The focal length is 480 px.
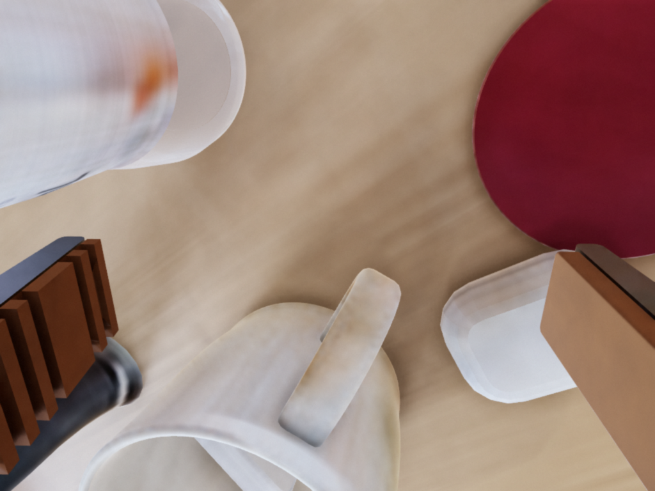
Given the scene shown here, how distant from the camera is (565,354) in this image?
0.067 meters

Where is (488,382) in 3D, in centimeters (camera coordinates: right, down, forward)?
(5.4, 4.6, 15.9)

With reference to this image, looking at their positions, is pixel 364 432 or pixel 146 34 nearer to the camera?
pixel 146 34

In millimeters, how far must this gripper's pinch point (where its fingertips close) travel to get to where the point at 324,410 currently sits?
48

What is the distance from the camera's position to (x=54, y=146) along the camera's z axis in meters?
0.090

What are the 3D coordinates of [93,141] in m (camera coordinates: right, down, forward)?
(-0.049, -0.022, 0.100)

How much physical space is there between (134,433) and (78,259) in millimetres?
68

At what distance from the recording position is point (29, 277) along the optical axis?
0.060m

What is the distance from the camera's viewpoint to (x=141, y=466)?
0.505 ft

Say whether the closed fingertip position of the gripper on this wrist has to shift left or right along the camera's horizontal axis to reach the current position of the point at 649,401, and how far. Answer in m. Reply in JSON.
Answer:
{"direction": "right", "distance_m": 0.033}

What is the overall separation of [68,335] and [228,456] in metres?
0.114

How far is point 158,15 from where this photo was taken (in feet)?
0.384

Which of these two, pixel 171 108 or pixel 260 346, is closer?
pixel 171 108

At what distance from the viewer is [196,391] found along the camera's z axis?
127 millimetres

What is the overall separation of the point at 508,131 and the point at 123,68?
109mm

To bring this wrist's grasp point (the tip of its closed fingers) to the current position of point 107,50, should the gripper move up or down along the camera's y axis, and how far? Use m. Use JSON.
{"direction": "up", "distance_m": 0.045}

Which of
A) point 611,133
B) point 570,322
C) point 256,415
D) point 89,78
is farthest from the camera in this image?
point 611,133

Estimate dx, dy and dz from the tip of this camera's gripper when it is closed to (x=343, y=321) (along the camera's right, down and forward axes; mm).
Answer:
(4, 11, 39)

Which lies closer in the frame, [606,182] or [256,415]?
[256,415]

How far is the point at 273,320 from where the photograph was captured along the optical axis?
166 millimetres

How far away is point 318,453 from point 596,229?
10.9 centimetres

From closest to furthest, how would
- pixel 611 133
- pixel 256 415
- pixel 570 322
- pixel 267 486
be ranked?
pixel 570 322 < pixel 256 415 < pixel 611 133 < pixel 267 486

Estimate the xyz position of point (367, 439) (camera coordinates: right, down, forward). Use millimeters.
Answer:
(11, 54, 132)

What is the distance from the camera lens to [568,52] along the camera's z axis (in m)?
0.136

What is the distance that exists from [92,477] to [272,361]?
0.181ft

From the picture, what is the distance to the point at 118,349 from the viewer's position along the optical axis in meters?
0.218

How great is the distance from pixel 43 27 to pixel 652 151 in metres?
0.154
